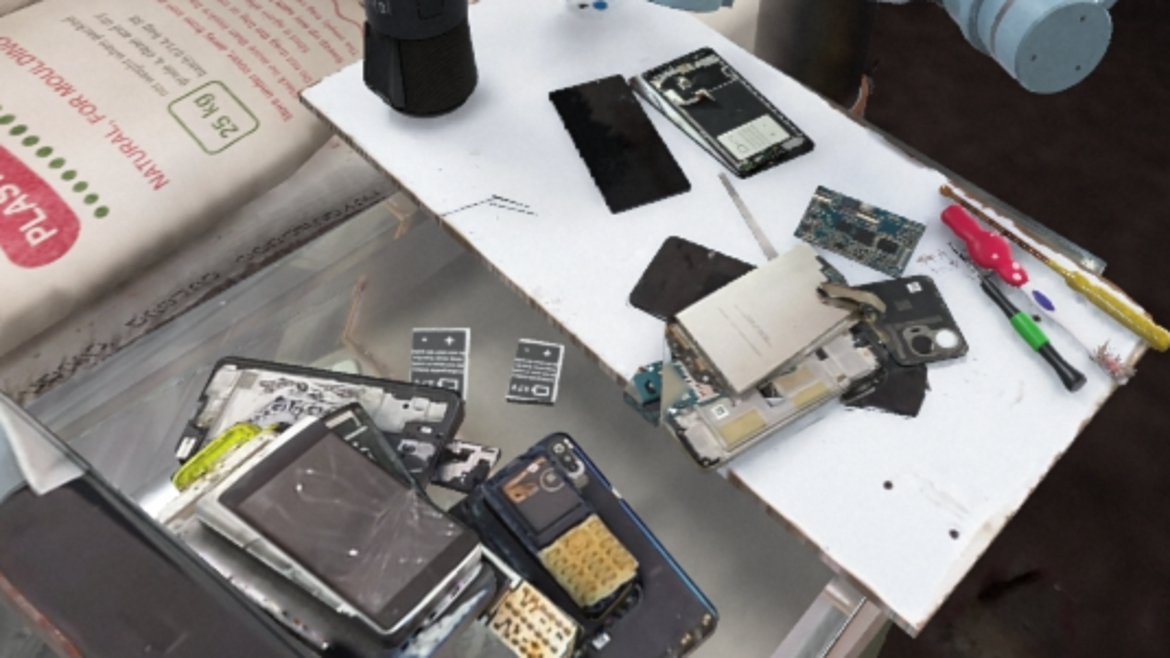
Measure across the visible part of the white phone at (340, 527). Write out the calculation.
True size ≈ 8.5 cm
Edges: (295, 590), (384, 466)
Size in pixels = √((384 - 295)² + (590 - 466)²) = 153 px
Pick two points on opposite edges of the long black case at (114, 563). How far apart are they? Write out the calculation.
True size ≈ 8.9 cm
Edges: (43, 642), (155, 518)
Size in pixels = √((155 - 43)² + (642 - 518)²) = 167 px
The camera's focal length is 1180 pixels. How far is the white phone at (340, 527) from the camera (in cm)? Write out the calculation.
Depth = focal length · true size / size in pixels = 1180 · 8.5 / 153 = 65.6 cm
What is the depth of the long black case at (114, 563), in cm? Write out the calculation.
Depth = focal length · true size / size in pixels = 1180 · 8.9 / 167 = 62.9 cm
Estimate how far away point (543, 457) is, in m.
0.771
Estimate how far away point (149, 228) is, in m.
1.385
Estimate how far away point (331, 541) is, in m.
0.684
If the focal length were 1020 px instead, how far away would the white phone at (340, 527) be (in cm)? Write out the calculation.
Depth = focal length · true size / size in pixels = 1020 · 8.5 / 153 = 56.7 cm
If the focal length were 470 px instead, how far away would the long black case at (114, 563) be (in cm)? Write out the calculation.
Depth = focal length · true size / size in pixels = 470 · 8.9 / 167 = 25.0 cm
